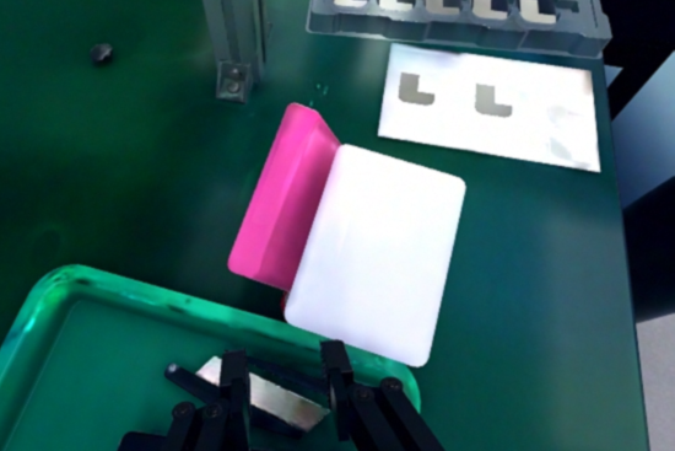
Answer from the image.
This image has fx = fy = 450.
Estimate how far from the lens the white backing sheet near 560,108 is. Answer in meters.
0.411m
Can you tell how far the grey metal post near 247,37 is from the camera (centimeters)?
38.4cm
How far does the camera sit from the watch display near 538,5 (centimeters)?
45.1cm
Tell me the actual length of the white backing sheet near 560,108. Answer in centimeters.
19.1cm
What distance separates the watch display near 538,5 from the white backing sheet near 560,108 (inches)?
4.7in
